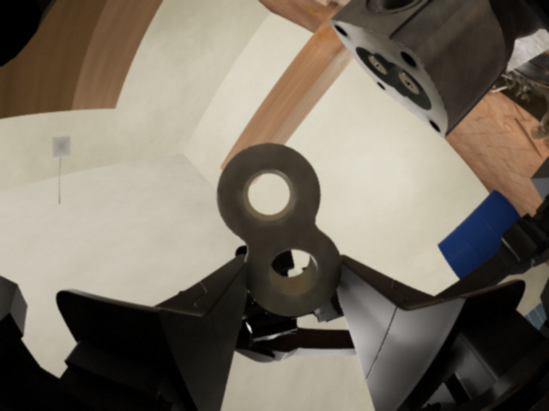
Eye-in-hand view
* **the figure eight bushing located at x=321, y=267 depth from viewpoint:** 3.7 inches
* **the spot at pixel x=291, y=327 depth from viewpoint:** 8.9 inches
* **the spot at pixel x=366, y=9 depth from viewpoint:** 4.0 inches
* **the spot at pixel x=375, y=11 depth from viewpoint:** 3.9 inches
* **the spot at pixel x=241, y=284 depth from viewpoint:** 3.4 inches
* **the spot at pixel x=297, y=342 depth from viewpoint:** 13.0 inches
